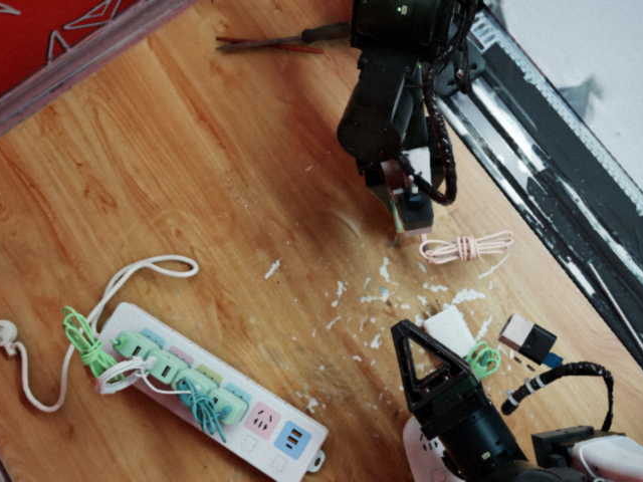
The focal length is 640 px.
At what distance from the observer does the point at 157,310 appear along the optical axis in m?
0.821

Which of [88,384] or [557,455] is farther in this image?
[88,384]

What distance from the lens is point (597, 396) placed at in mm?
732

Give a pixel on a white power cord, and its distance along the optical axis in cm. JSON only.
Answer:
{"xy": [3, 328], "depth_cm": 82.4}

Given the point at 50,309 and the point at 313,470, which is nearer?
the point at 313,470

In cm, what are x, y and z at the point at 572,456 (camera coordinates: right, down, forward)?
(21.8, 18.7, 54.6)

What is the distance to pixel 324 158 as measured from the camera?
82.9cm

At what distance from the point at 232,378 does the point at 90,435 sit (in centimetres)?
20.1

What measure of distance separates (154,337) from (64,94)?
0.371 meters

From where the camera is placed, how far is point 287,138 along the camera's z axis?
84.0cm

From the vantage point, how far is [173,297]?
82.1 cm

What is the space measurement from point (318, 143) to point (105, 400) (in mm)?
422

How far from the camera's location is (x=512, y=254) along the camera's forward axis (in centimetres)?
77.5

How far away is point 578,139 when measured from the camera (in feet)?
2.578

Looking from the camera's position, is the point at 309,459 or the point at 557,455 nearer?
the point at 557,455

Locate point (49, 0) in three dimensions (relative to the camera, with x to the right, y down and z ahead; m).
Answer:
(-0.363, -0.322, 0.867)

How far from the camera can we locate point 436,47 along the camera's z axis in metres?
0.571

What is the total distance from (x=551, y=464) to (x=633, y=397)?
22.7 centimetres
